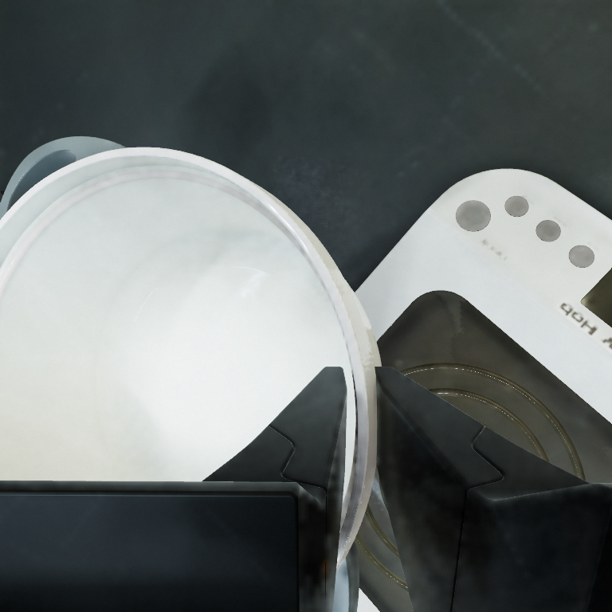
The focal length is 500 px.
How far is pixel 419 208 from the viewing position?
22.8 centimetres

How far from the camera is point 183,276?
0.566 ft

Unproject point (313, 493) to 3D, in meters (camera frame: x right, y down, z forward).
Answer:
(0.001, 0.021, 0.055)

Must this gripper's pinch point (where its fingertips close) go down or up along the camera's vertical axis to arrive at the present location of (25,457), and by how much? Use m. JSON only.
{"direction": "down", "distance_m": 0.027}

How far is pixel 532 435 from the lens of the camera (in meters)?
0.179

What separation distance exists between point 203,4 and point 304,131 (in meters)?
0.099

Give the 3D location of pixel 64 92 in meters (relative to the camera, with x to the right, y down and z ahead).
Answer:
(-0.151, -0.133, 0.310)

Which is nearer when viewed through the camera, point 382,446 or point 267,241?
point 382,446

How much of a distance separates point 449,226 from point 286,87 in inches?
4.79

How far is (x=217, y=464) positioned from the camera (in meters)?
0.165

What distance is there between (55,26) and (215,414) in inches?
11.37

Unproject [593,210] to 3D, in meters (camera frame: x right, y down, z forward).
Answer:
(0.107, -0.035, 0.185)

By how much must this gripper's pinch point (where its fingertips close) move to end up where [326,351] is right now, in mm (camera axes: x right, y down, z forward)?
(-4, -5, 44)

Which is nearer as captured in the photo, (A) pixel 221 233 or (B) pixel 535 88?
(A) pixel 221 233

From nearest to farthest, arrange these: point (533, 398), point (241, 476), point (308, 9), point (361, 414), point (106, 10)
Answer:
point (241, 476), point (361, 414), point (533, 398), point (308, 9), point (106, 10)

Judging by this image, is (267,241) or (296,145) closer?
(267,241)

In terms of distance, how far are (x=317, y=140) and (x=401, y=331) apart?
11.0 cm

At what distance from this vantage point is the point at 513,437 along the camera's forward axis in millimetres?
181

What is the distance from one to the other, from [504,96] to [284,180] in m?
0.108

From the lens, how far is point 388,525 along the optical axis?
0.647 feet

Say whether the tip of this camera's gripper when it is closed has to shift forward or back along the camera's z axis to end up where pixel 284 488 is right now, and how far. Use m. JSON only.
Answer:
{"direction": "back", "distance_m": 0.075}

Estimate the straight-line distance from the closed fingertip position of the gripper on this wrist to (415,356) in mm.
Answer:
92

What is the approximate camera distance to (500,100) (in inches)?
8.52

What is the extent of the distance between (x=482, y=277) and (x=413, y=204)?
5.9cm

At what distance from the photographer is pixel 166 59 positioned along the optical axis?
0.925 feet

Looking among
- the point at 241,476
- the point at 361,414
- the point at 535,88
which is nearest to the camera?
the point at 241,476

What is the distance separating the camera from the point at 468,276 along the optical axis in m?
0.188
